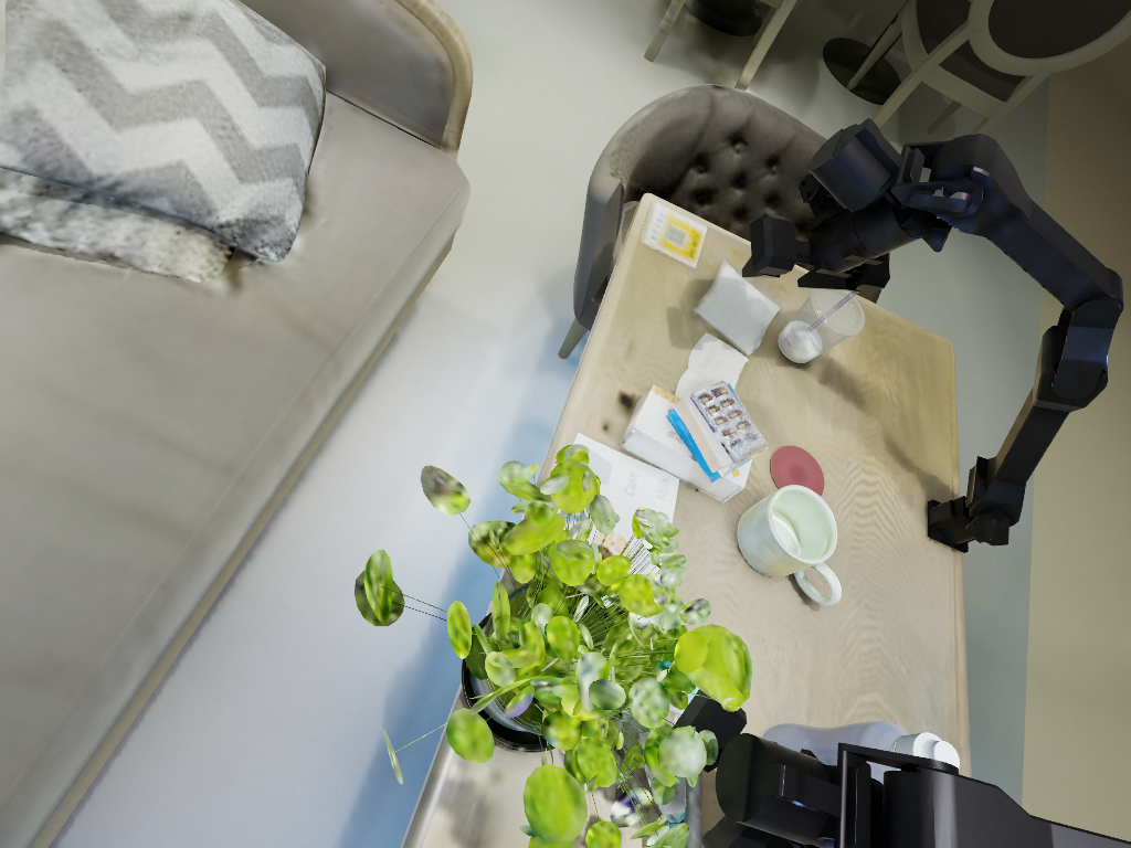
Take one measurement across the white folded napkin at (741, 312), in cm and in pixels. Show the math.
Real size ≈ 11.3 cm
Opposite edges: (709, 288), (765, 330)
Size in the image = √((765 − 709)² + (330 − 288)²) = 70 px
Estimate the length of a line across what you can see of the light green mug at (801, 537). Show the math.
Real size ≈ 11.3 cm
Opposite edges: (780, 577), (822, 499)
Size in the image = √((822 − 780)² + (577 − 499)²) = 89 px
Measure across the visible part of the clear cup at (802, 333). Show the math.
Real size ≈ 6.9 cm
Opposite edges: (790, 320), (821, 353)
Size in the image = √((821 − 790)² + (353 − 320)²) = 45 px
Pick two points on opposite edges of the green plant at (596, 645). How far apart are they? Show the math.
Real size ≈ 21.9 cm
Opposite edges: (452, 645), (746, 645)
Size in the image = 746 − 452 = 294 px
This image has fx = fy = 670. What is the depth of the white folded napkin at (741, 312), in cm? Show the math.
Depth = focal length × real size ÷ size in the image = 670 × 11.3 ÷ 70 = 108.2 cm
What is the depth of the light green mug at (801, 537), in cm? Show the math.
Depth = focal length × real size ÷ size in the image = 670 × 11.3 ÷ 89 = 85.1 cm
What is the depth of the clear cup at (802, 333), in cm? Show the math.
Depth = focal length × real size ÷ size in the image = 670 × 6.9 ÷ 45 = 102.7 cm
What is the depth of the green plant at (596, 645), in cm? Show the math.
Depth = focal length × real size ÷ size in the image = 670 × 21.9 ÷ 294 = 49.9 cm
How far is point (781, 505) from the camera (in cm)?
89.4
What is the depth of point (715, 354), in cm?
100.5
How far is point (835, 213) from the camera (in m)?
0.718
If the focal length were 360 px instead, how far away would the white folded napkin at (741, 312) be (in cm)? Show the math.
Depth = focal length × real size ÷ size in the image = 360 × 11.3 ÷ 70 = 58.1 cm
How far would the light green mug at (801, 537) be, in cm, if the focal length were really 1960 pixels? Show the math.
Depth = focal length × real size ÷ size in the image = 1960 × 11.3 ÷ 89 = 248.9 cm
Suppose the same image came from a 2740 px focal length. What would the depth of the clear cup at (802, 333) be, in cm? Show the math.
Depth = focal length × real size ÷ size in the image = 2740 × 6.9 ÷ 45 = 420.1 cm
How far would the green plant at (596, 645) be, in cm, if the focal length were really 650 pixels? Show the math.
Depth = focal length × real size ÷ size in the image = 650 × 21.9 ÷ 294 = 48.4 cm
